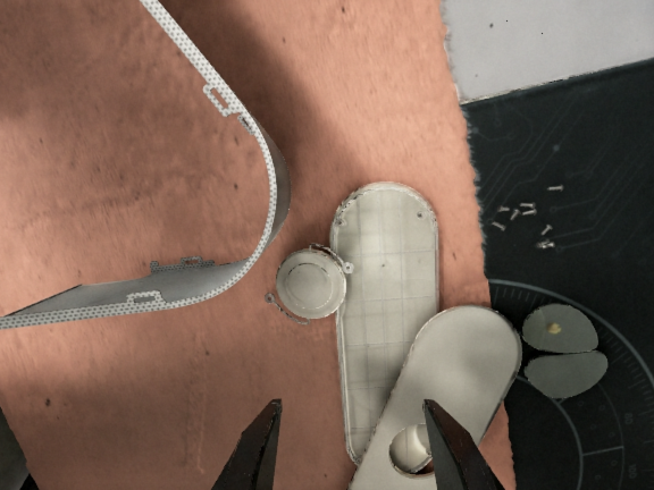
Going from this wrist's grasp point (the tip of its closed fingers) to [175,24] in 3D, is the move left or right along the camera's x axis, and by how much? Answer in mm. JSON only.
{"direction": "left", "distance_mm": 54}

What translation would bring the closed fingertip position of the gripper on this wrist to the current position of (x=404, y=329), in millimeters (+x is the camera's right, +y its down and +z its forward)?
(33, -14, 51)

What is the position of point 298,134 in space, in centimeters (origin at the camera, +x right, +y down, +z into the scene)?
(-1.4, -5.4, 15.5)

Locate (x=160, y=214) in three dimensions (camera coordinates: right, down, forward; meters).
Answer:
(-0.085, -0.015, 0.164)

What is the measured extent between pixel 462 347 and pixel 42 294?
0.740 feet

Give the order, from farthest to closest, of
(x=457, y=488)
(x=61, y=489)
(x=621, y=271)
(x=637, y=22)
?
(x=61, y=489)
(x=621, y=271)
(x=637, y=22)
(x=457, y=488)

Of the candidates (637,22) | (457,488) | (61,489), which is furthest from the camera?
(61,489)

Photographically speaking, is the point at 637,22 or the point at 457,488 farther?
the point at 637,22

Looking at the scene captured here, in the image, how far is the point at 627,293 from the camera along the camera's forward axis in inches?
6.57

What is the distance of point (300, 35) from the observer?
147mm

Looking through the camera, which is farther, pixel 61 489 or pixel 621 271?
pixel 61 489

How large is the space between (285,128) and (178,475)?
0.21 metres

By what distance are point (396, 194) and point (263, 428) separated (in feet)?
0.37

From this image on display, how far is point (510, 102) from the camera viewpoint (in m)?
0.15

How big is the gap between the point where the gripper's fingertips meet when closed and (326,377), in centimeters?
6.4

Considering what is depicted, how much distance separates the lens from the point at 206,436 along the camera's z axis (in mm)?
189

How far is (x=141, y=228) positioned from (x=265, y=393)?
0.11m

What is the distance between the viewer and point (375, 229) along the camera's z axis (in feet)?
0.52

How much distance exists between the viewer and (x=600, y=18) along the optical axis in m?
0.14

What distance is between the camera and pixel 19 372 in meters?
0.19

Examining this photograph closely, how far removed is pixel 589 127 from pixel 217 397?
0.24m

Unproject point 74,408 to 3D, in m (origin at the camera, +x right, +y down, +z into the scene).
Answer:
(-0.146, 0.095, 0.188)

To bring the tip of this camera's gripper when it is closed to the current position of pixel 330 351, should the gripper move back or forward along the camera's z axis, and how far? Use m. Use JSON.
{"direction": "forward", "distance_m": 0.058}

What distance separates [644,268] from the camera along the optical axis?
164 millimetres

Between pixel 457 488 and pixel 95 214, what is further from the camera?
pixel 95 214

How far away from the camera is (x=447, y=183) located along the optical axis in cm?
15.7

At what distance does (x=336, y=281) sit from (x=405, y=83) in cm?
10.2
